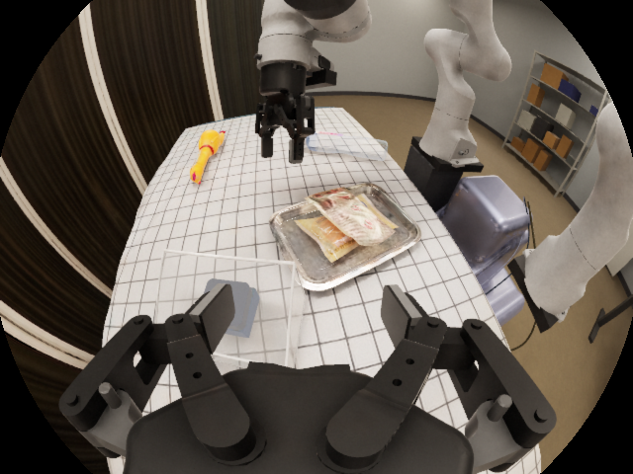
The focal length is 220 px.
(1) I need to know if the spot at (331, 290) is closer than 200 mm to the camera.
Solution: No.
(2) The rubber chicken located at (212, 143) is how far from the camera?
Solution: 569 mm.
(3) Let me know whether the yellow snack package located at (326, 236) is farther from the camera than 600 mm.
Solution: No.
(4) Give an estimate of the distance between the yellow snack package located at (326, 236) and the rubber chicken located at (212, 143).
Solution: 465 mm.
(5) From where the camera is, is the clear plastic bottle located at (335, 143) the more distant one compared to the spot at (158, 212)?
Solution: Yes.
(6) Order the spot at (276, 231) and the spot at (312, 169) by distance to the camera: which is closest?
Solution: The spot at (276, 231).
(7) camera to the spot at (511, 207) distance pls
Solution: 434 mm.
